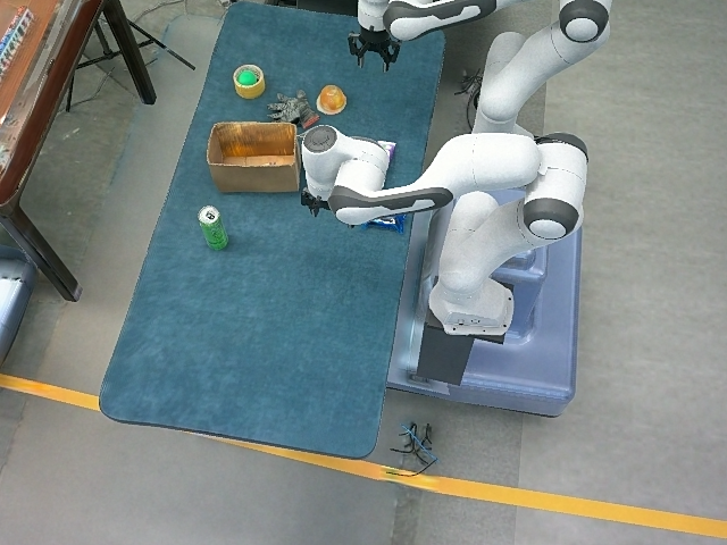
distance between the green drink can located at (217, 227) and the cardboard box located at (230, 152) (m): 0.31
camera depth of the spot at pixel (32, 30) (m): 2.58
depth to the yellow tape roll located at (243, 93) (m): 2.42
